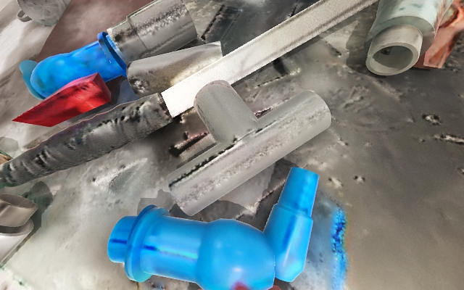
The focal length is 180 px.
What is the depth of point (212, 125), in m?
0.10
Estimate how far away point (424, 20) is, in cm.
9.2
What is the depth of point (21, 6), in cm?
17.1
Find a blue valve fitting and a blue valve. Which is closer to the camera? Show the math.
Blue valve fitting: pixel (75, 85), depth ≈ 11.1 cm
Blue valve: pixel (175, 242), depth ≈ 7.4 cm
Compare the depths: 7.4 < 11.1
Closer to the camera: blue valve
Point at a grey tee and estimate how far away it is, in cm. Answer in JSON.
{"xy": [212, 177], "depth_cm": 8.4}
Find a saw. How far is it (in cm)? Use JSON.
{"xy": [107, 127], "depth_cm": 11.2}
